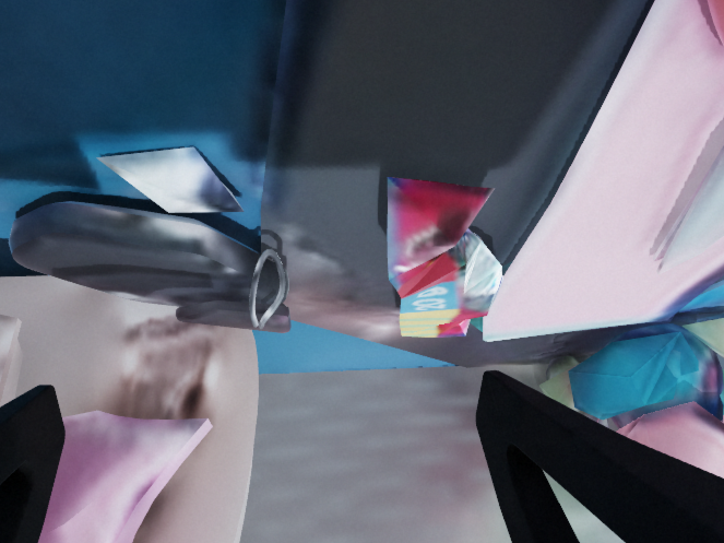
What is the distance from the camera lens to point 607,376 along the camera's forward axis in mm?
294

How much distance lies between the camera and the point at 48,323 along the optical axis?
17.6 centimetres

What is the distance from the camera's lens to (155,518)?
6.08 inches

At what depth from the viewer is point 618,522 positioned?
0.077 metres

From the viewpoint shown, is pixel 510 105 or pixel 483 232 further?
pixel 483 232

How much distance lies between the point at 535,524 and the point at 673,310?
222mm

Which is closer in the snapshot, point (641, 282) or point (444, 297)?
point (444, 297)

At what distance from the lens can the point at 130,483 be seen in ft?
0.402

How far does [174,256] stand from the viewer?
151 millimetres

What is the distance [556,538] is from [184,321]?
134 mm

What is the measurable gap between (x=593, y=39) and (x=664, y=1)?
0.013 meters

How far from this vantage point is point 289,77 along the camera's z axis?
0.374 feet

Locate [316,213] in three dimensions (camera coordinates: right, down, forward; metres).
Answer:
(-0.015, -0.019, 0.169)

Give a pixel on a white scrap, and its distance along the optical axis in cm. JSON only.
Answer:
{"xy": [184, 184], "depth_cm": 13.8}

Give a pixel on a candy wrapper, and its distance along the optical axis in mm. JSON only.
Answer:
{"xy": [425, 279], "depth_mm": 181}

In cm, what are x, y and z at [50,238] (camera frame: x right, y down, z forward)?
(-8.7, -0.9, 14.0)

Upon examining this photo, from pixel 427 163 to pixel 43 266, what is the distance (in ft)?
0.389

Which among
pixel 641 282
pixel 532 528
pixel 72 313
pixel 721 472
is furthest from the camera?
pixel 721 472

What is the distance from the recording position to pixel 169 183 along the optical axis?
0.136m
